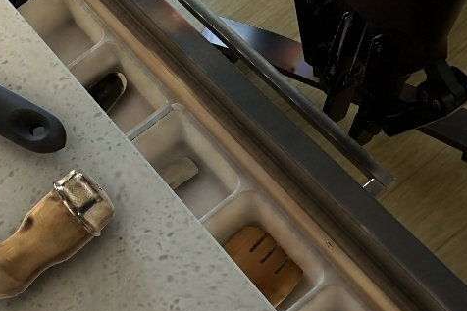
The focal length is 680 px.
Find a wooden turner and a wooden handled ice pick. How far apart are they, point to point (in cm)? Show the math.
Wooden turner: pixel (268, 281), depth ≈ 50.1 cm
Wooden handled ice pick: pixel (26, 256), depth ≈ 36.1 cm
Difference in the image plane ≈ 15.1 cm
Depth difference = 50.1 - 36.1 = 14.0 cm
Straight-line distance = √(difference in the image plane² + depth difference²) = √(15.1² + 14.0²) = 20.6 cm
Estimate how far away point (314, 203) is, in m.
0.444
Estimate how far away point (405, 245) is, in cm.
39.1
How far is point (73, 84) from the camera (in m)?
0.440
